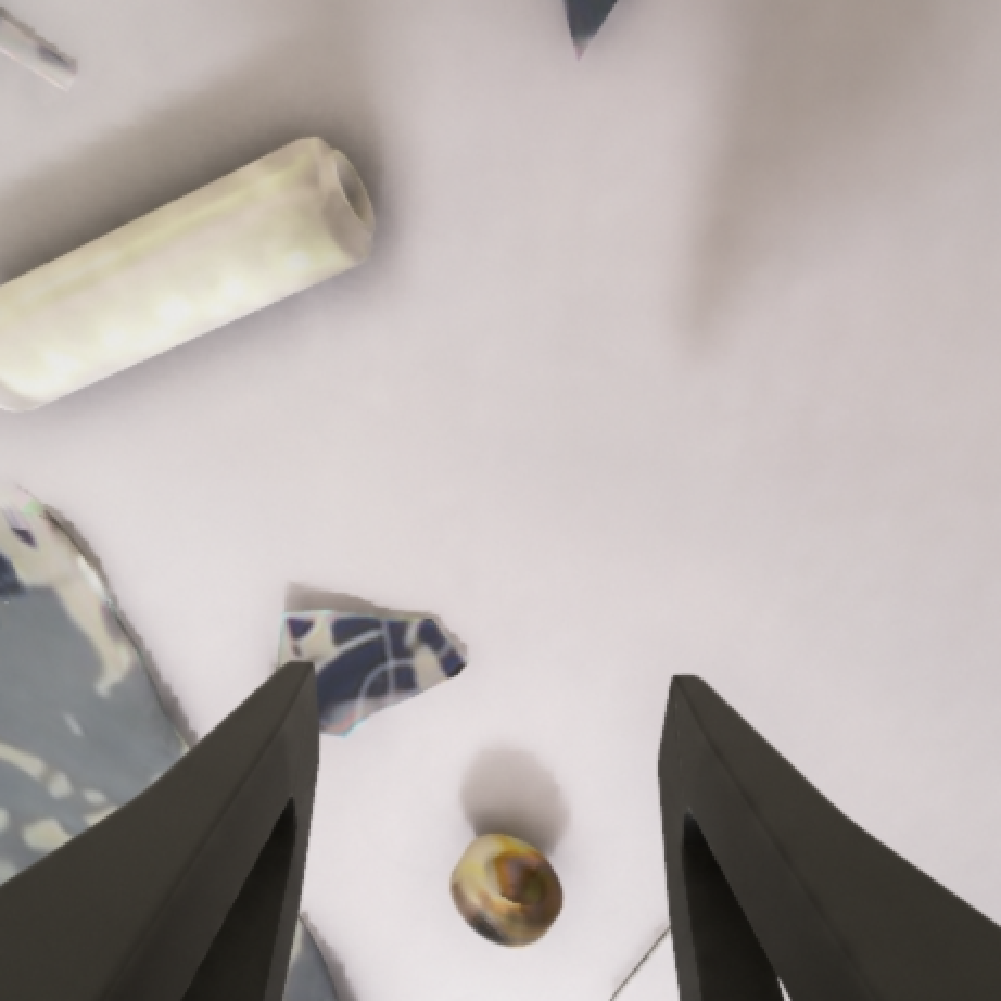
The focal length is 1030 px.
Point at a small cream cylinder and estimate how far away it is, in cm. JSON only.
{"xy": [255, 224], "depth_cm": 12.1}
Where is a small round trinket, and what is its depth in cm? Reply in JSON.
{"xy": [507, 867], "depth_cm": 16.9}
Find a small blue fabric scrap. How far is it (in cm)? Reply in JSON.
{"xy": [363, 685], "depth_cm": 16.3}
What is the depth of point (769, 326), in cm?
13.3
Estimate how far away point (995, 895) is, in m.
0.165
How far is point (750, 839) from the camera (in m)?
0.082
